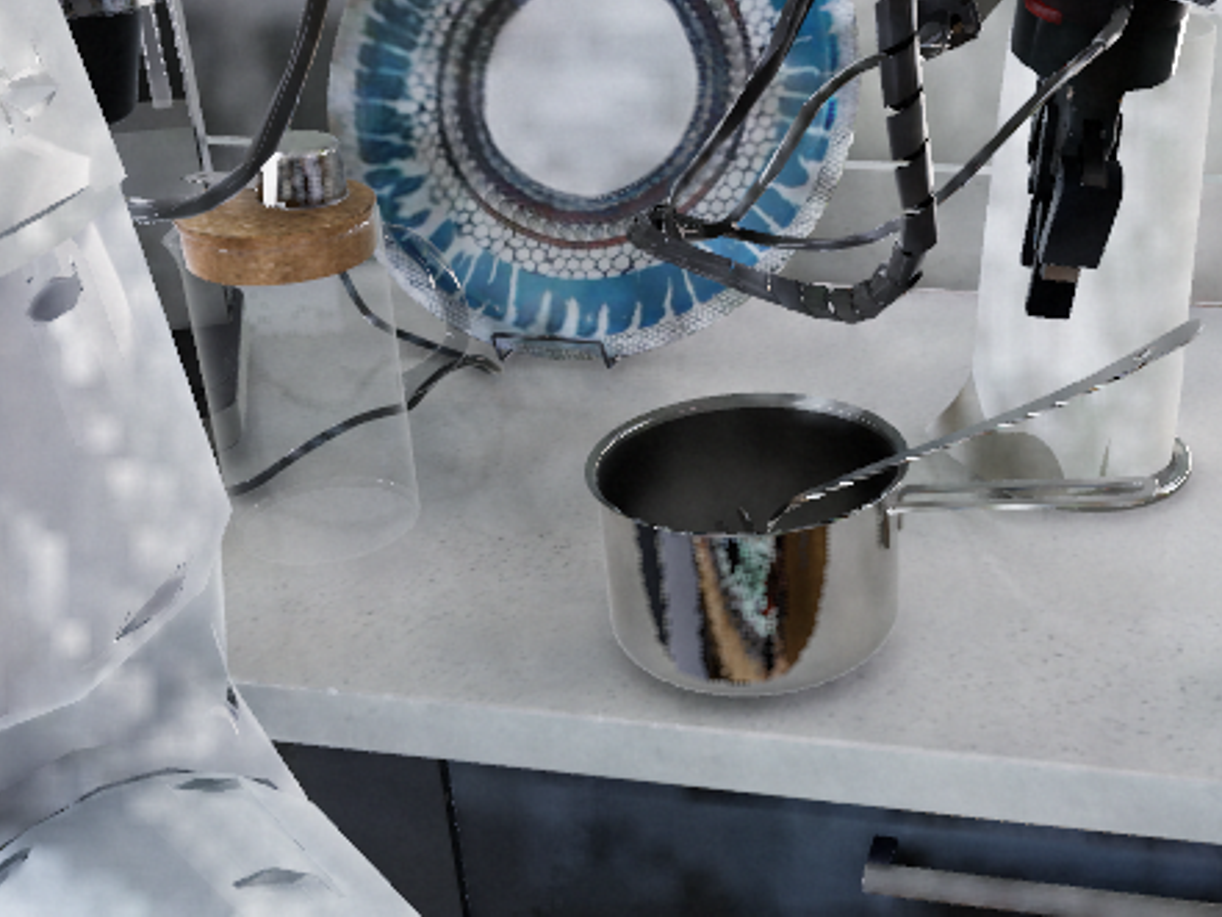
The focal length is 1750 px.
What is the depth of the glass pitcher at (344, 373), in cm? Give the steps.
True span ≈ 15.8 cm
Endpoints: (207, 406), (467, 344)
Apparent span = √((467 - 207)² + (406 - 344)²) = 267 px
Depth = focal length · true span / apparent span = 1750 · 15.8 / 267 = 103.6 cm
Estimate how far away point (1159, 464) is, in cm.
109.9
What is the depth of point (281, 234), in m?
0.957
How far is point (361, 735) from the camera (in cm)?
93.4
